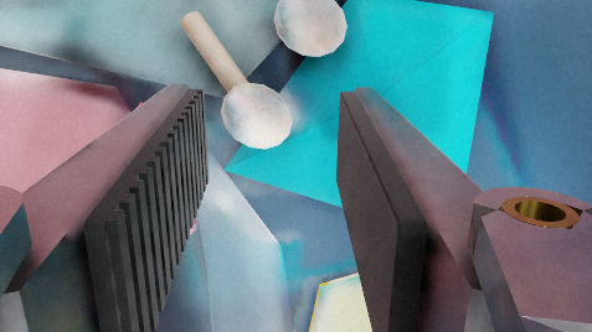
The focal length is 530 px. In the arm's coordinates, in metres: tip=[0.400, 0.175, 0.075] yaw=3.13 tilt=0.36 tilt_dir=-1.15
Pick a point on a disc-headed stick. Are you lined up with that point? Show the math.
Disc-headed stick: pixel (248, 102)
Going straight down, the gripper lands at: (290, 140)
Error right in the image: about -0.008 m
Error up in the image: about 0.009 m
Image right, in the arm's axes = (cos(yaw), sin(yaw)) = (cos(3.13), sin(3.13)) = (-1.000, 0.012)
Image up, in the arm's axes = (-sin(yaw), cos(yaw)) = (-0.012, -1.000)
Move = error right * image right + error up * image up = -0.008 * (-1.000, 0.012) + 0.009 * (-0.012, -1.000) = (0.008, -0.009) m
Goal = tip + move = (0.400, 0.175) + (0.008, -0.009) = (0.408, 0.166) m
Distance to move = sqrt(0.008^2 + (-0.009)^2) = 0.012 m
Lined up (within 0.02 m)? 0.012 < 0.02, so yes
